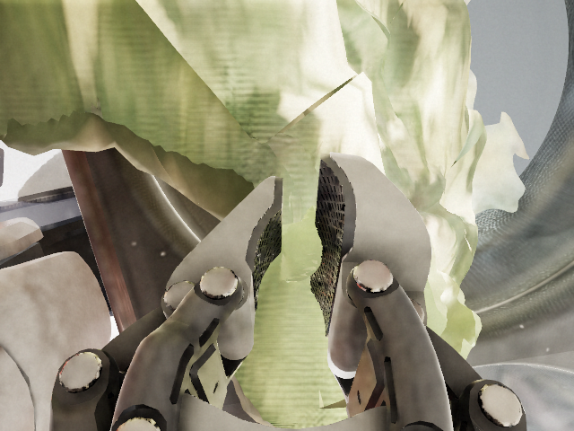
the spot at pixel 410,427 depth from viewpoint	62 mm
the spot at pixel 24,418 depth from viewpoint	335 mm
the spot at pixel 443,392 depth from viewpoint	64 mm
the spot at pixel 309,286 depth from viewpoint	139 mm
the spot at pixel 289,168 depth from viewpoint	175 mm
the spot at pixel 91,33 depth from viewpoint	159 mm
